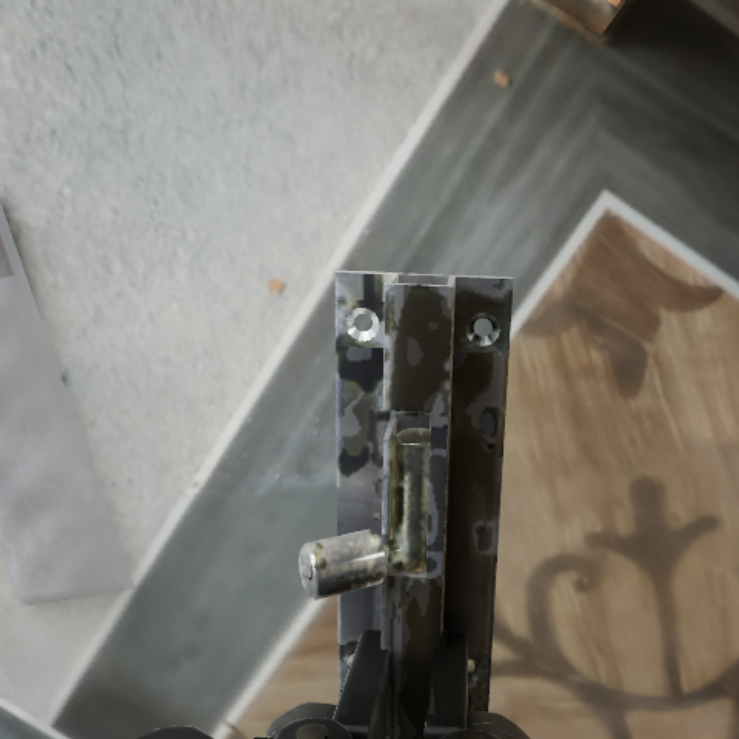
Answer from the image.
Q: I need the offset from my fingertips to the translucent plastic packet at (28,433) along my own left/right, up/down and forward/back axes.
A: I'd say 11.5 centimetres to the left, 4.1 centimetres up and 5.3 centimetres forward.
